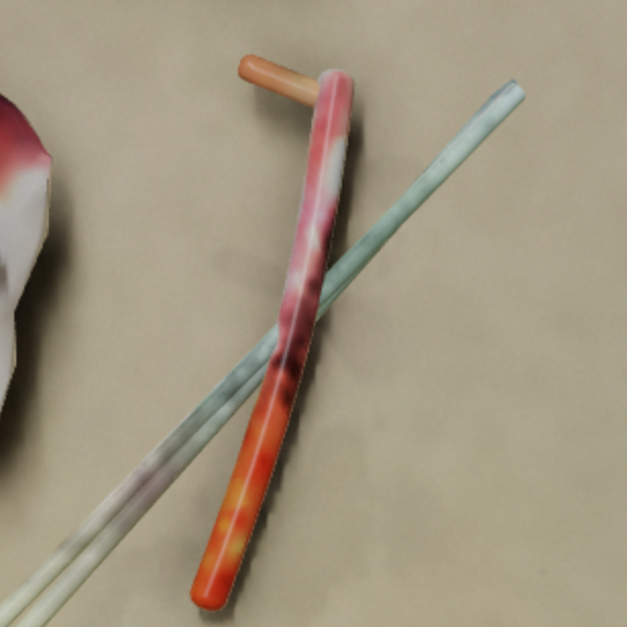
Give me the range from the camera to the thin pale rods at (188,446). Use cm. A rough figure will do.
about 71 cm

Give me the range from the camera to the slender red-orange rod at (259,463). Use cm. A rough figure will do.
about 71 cm

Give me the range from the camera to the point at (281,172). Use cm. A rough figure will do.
about 75 cm

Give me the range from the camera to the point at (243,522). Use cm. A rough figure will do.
about 71 cm

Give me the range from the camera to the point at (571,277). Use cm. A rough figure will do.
about 74 cm

